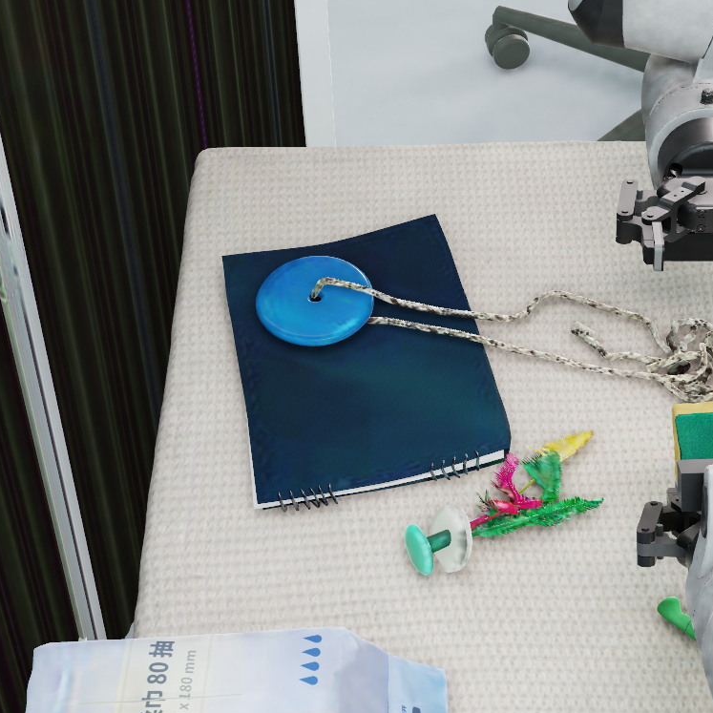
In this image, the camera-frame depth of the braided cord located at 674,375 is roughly 1.6 m.
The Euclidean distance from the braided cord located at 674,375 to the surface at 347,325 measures 0.3 m.
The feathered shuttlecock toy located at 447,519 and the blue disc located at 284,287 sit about 0.3 m from each other.
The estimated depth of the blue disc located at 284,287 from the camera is 1.7 m.
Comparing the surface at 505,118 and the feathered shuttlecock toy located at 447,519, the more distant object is the surface at 505,118.
